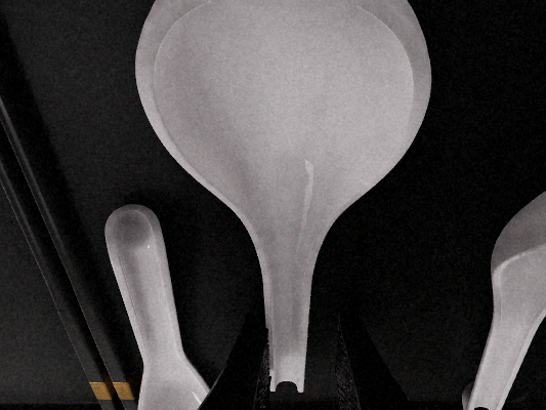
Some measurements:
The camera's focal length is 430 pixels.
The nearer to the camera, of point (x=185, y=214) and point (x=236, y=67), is point (x=236, y=67).
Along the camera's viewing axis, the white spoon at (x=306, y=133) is 8.7 centimeters out.
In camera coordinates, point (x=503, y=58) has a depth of 7.8 centimeters.
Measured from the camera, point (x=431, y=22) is 7.4 centimeters away.
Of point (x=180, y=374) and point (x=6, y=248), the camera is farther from point (x=180, y=374).
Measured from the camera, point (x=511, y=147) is 9.3 centimeters away.
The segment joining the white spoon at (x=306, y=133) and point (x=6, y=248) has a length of 9.3 centimeters.
